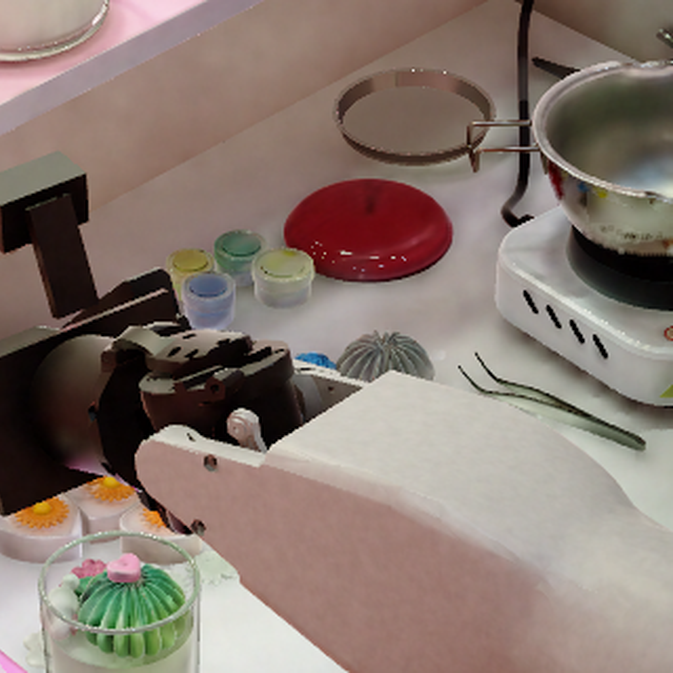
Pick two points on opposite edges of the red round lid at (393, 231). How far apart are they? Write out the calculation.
Physical size ≈ 9.8 cm
Edge pixels: (284, 231), (453, 231)
Size in pixels = 453 - 284 = 169 px
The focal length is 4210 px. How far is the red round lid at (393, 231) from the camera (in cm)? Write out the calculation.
Depth = focal length · physical size / size in pixels = 4210 · 9.8 / 169 = 244.1 cm
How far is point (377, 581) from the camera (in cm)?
158.9
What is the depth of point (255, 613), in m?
2.166
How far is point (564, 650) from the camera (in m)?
1.549
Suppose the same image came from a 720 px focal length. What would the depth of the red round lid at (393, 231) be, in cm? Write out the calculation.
Depth = focal length · physical size / size in pixels = 720 · 9.8 / 169 = 41.8 cm
